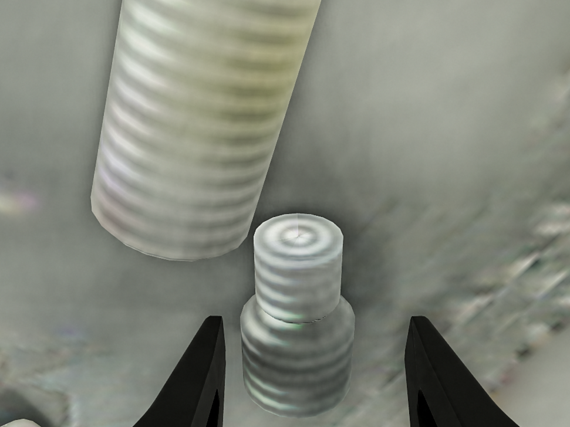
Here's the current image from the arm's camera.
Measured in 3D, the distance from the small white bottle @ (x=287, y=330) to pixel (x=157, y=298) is 3.6 centimeters.
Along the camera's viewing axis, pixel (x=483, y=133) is 12.7 centimeters out.
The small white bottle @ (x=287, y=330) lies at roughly 12.6 centimeters from the camera.
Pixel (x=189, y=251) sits 10.7 centimeters from the camera.
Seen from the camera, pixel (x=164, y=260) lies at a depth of 14.2 centimeters.
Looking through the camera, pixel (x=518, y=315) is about 15.1 centimeters away.
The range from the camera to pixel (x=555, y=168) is 13.1 centimeters.
